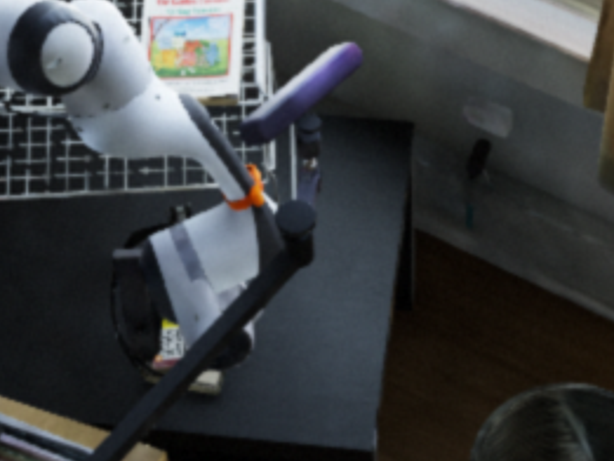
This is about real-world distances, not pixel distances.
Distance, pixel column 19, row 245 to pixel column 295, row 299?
~0.41 meters.
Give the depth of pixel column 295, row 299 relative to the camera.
~3.18 meters.
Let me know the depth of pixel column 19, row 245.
~3.24 meters.
